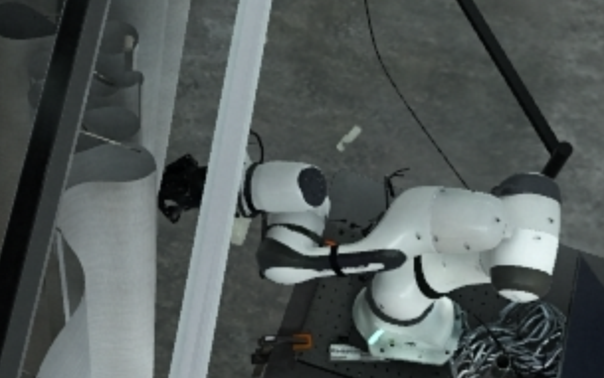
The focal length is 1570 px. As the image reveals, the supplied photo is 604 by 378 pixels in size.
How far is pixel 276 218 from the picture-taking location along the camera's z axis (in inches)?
105.06

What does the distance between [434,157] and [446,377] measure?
139.8 centimetres

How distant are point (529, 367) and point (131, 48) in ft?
5.491

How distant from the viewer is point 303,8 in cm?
465.6

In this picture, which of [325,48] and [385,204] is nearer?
[385,204]

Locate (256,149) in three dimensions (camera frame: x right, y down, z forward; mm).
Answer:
(-128, -112, 4448)

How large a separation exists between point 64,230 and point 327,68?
9.451 feet

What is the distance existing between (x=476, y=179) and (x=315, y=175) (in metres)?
1.944

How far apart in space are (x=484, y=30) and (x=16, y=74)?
1579mm

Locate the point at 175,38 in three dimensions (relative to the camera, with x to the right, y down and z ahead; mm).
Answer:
(-175, -209, 2187)

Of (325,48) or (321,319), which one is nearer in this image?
(321,319)

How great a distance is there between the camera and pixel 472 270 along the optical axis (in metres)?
2.741

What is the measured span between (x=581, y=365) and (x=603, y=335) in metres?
0.132

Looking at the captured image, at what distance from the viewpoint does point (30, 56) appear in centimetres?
177.9

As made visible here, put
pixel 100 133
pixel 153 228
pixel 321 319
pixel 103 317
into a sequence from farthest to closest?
pixel 321 319 → pixel 103 317 → pixel 153 228 → pixel 100 133

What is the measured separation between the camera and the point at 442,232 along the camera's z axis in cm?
254.4

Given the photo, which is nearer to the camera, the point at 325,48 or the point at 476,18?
the point at 476,18

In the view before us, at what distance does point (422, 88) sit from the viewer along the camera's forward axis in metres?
4.598

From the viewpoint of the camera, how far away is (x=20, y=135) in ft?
6.401

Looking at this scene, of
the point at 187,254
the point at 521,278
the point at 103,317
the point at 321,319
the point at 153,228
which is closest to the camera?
the point at 153,228

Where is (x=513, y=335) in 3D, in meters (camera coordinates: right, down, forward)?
(0.437, 0.303, 3.231)

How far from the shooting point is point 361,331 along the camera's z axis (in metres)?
3.166

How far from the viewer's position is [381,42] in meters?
4.644
